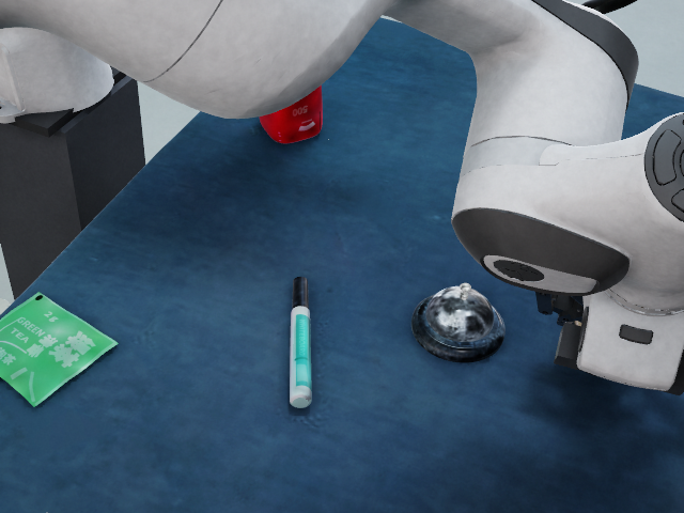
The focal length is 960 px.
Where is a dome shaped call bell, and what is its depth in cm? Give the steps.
Position in the image: (460, 330)
Edges: (431, 353), (486, 299)
Span in the image = √((486 − 431)² + (353 − 299)²) = 77 px
Real span ≈ 6.9 cm
Depth = focal length × real span / span in the image = 960 × 6.9 / 77 = 86.0 cm
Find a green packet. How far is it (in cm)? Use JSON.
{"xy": [59, 345], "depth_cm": 82.1}
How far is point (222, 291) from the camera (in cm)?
89.0
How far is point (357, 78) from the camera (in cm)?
117.9
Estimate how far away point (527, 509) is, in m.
0.732
